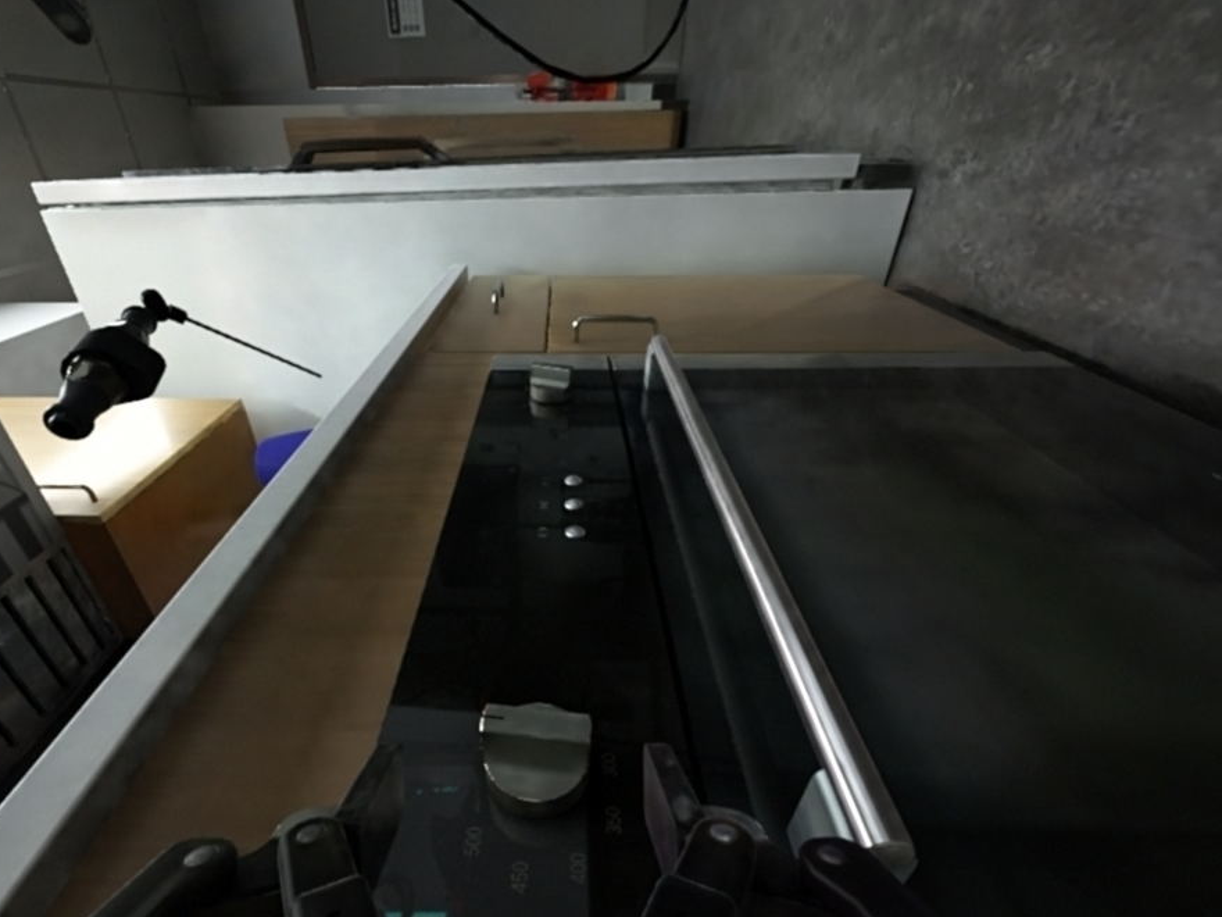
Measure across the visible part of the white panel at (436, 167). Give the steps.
Actual size ≈ 161.3 cm
Edge pixels: (123, 175), (860, 157)
Size in pixels = √((860 − 123)² + (175 − 157)²) = 737 px
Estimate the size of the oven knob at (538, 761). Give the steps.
Actual size ≈ 3.7 cm
Edge pixels: (484, 761), (589, 761)
Size in pixels = 589 − 484 = 105 px
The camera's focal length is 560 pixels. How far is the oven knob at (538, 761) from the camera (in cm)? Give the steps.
Distance = focal length × actual size ÷ size in pixels = 560 × 3.7 ÷ 105 = 19.7 cm
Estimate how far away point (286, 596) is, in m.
0.330
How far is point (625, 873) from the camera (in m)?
0.181
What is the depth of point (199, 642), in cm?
27.9
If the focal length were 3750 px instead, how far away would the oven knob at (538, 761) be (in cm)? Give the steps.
Distance = focal length × actual size ÷ size in pixels = 3750 × 3.7 ÷ 105 = 132.1 cm
